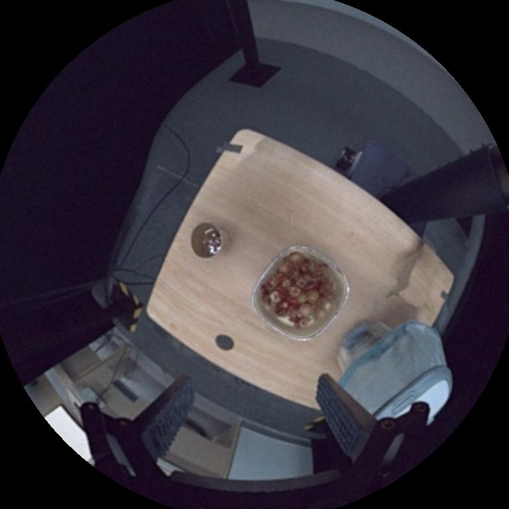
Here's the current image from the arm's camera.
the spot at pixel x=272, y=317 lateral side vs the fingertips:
right
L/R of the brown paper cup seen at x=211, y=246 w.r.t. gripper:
left
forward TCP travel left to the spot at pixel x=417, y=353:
8.2 cm
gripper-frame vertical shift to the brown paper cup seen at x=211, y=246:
up 15.3 cm
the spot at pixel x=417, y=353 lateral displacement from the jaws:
right 27.2 cm
